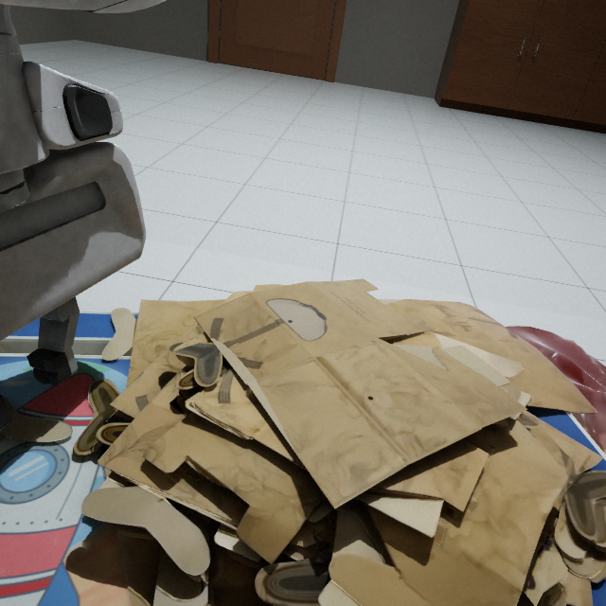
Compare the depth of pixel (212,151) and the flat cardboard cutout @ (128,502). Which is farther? pixel (212,151)
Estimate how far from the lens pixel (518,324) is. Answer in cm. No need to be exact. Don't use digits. ninety-four centimetres
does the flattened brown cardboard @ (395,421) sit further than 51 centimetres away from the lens no
